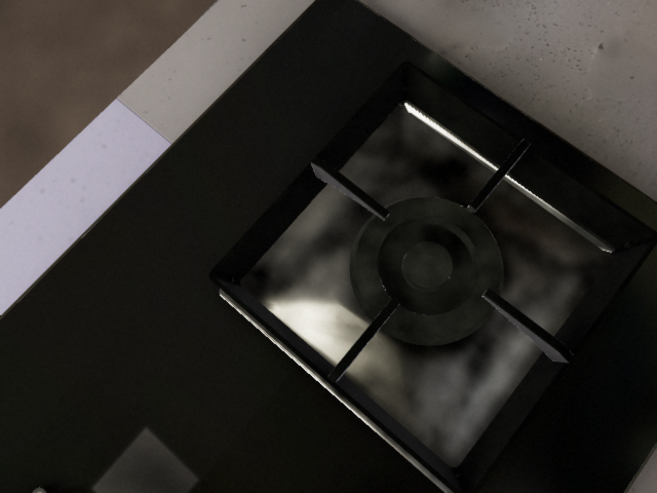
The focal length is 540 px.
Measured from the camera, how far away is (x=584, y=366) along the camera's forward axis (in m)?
0.394

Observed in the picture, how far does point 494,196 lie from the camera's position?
16.87 inches

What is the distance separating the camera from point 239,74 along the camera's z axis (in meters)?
0.480

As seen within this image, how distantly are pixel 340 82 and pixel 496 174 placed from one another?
17.4 centimetres

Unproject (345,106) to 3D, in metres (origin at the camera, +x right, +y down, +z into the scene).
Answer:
(0.014, -0.120, 0.458)

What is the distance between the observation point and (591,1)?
0.490 meters

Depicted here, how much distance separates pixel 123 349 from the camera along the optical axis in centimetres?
40.7

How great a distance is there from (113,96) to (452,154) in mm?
1230

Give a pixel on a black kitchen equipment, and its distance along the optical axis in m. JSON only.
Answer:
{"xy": [412, 87], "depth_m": 0.410}

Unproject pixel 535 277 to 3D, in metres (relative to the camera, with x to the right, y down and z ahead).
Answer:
(0.156, 0.024, 0.403)

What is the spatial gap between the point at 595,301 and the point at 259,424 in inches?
9.82

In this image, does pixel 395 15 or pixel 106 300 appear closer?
pixel 106 300

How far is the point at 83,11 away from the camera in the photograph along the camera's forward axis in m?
1.495

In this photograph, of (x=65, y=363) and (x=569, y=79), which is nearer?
(x=65, y=363)

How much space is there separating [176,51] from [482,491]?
442mm

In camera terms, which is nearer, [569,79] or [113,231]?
[113,231]

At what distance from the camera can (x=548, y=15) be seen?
1.597 ft

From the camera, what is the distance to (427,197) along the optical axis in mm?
396
